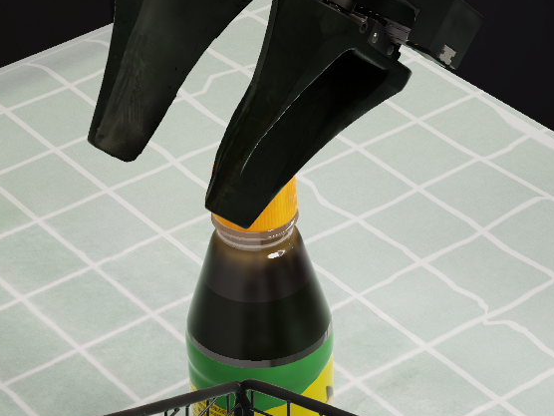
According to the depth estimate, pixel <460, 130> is 1092 mm from the camera.
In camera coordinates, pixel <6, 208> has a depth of 1046 mm.
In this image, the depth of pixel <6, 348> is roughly 956 mm.
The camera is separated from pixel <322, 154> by 1078 mm.
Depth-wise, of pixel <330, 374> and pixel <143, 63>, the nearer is pixel <143, 63>.
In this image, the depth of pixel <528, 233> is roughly 1017 mm.
